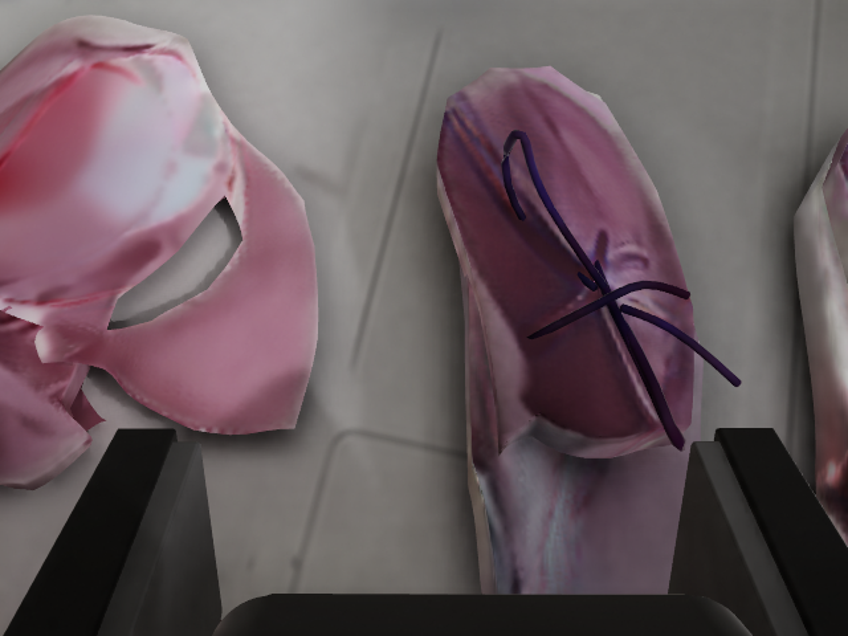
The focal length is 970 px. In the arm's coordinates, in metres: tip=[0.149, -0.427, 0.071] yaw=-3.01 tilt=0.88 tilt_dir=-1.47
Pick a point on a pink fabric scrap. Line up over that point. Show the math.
Pink fabric scrap: at (125, 186)
Going straight down, the gripper lands at: (424, 594)
Error right in the image ≈ -0.064 m
Error up in the image ≈ 0.083 m
Image right, in the arm's axes = (cos(yaw), sin(yaw)) = (cos(-3.01), sin(-3.01)) = (-0.991, -0.131)
Image up, in the arm's axes = (-sin(yaw), cos(yaw)) = (0.131, -0.991)
Move = error right × image right + error up × image up = -0.064 × (-0.991, -0.131) + 0.083 × (0.131, -0.991) = (0.074, -0.074) m
Target = tip + move = (0.149, -0.427) + (0.074, -0.074) = (0.223, -0.501) m
Length of the move = √(0.074² + (-0.074)²) = 0.105 m
Already lined up (within 0.02 m)? 0.105 ≥ 0.02, so no
